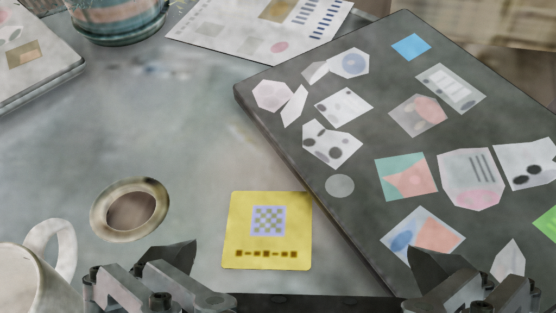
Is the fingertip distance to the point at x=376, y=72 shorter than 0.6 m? yes
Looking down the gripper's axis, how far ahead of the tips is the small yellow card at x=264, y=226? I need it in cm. It's 20.3 cm.
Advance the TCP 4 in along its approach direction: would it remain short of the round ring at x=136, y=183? yes
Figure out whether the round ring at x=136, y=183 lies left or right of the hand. That's left.
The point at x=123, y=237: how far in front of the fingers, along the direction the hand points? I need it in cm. Around 20.2 cm forward.
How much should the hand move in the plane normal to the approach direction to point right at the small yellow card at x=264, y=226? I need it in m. The in-plane displacement from the gripper axis to the small yellow card at x=264, y=226 amounts to 0.025 m to the left and 0.051 m down.
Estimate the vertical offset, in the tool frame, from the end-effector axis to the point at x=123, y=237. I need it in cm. The up/down offset of the point at x=123, y=237 from the tool axis, in the end effector's frame, is 6.1 cm down.
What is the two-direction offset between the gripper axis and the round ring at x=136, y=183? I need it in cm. To center the round ring at x=136, y=183 on the tool axis, the gripper moves 15.4 cm to the left and 2.0 cm down.
